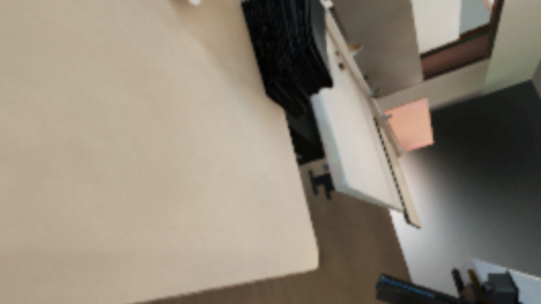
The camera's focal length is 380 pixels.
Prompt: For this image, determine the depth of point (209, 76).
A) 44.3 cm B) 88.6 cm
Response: A

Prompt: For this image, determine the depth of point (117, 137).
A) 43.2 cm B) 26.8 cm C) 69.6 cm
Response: B

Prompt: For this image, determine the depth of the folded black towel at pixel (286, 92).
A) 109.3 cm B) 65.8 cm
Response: B

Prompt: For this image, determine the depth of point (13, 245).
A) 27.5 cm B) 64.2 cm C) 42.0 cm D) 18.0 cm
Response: D

